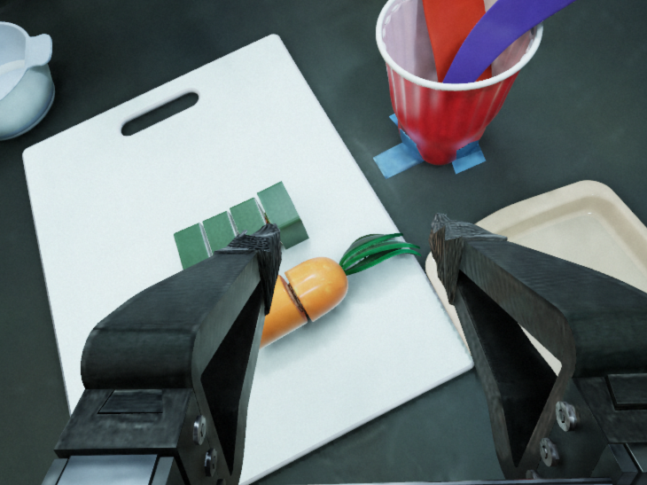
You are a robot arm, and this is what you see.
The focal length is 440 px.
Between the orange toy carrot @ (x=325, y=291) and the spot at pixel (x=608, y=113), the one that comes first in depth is the orange toy carrot @ (x=325, y=291).
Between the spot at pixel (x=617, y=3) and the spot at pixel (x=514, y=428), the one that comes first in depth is the spot at pixel (x=514, y=428).
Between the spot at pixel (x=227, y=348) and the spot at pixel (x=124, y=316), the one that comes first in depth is the spot at pixel (x=124, y=316).
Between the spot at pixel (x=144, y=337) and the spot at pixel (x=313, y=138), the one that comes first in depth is the spot at pixel (x=144, y=337).
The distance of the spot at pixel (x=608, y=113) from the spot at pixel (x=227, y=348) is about 14.7 in.
